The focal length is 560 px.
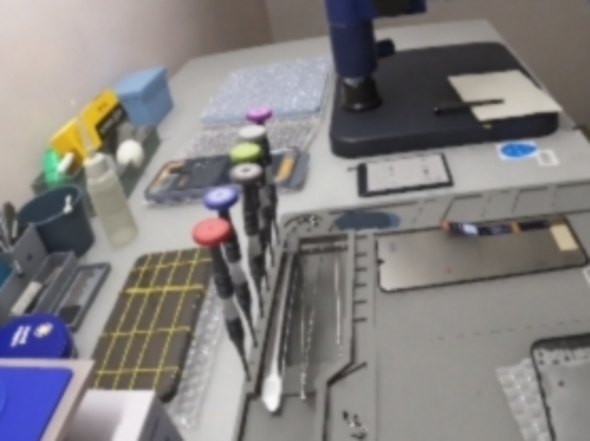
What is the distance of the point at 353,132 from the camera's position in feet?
1.959

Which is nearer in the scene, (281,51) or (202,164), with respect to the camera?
(202,164)

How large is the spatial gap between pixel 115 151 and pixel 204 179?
14.8 cm

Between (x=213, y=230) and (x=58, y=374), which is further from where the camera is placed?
(x=213, y=230)

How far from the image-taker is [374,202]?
0.501 metres

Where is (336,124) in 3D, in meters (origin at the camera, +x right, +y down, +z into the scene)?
(0.046, -0.109, 0.626)

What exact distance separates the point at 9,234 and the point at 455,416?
40.8 centimetres

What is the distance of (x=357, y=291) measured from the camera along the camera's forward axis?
407 mm

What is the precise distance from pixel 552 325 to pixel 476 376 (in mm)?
67

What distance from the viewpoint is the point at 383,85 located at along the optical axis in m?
0.708

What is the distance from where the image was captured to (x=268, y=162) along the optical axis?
426 mm

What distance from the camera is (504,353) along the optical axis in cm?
32.5

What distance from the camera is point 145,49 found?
3.100 ft

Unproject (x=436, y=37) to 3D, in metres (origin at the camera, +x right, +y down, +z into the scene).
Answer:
(0.248, -0.334, 0.956)

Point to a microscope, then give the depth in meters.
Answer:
(372, 85), 0.636 meters

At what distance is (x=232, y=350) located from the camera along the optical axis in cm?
38.3

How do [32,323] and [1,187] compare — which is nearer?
[32,323]

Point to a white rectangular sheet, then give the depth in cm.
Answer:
(516, 90), 61.1 cm

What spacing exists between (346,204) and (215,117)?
1.029 ft
